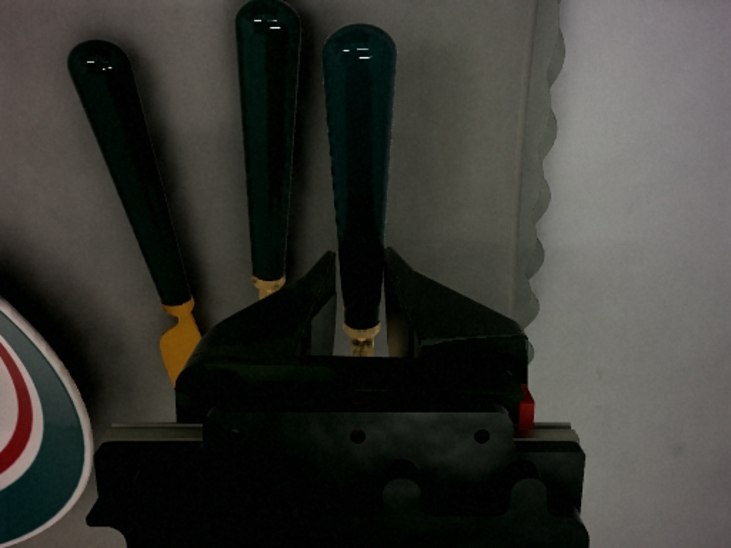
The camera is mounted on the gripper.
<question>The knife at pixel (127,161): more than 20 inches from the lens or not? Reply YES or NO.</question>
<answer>NO</answer>
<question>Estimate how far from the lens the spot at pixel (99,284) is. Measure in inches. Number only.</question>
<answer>9.7</answer>
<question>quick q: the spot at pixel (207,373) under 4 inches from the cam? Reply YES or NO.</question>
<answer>NO</answer>
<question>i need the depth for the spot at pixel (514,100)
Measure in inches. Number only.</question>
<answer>7.9</answer>
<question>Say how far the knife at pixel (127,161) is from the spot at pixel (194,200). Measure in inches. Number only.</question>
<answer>1.1</answer>
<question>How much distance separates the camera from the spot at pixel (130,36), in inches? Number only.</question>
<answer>7.5</answer>
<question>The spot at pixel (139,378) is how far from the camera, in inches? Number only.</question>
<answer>10.9</answer>
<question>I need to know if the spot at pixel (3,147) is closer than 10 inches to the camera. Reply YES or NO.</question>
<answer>YES</answer>
